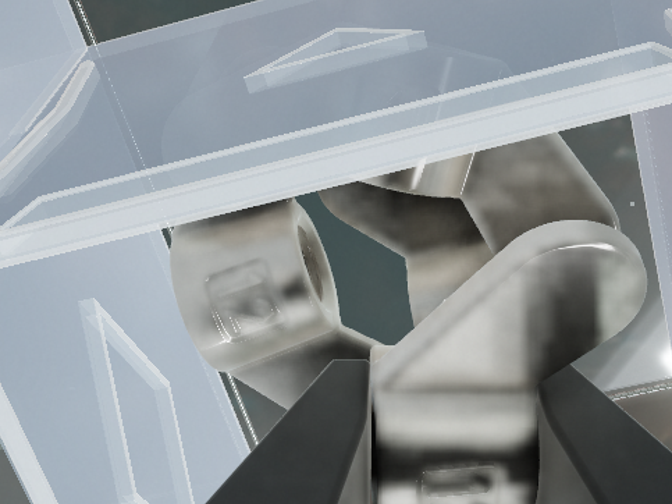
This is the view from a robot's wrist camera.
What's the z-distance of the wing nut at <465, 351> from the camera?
about 9.8cm
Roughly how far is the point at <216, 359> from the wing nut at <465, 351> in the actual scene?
about 4.2cm
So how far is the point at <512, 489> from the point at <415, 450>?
about 1.1cm
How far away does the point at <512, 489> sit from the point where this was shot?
about 10.1cm
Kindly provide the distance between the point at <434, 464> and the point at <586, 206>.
about 3.5cm
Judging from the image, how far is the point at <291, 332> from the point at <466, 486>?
about 3.6cm
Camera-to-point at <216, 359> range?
about 13.0cm
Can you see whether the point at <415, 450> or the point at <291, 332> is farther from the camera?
the point at <291, 332>
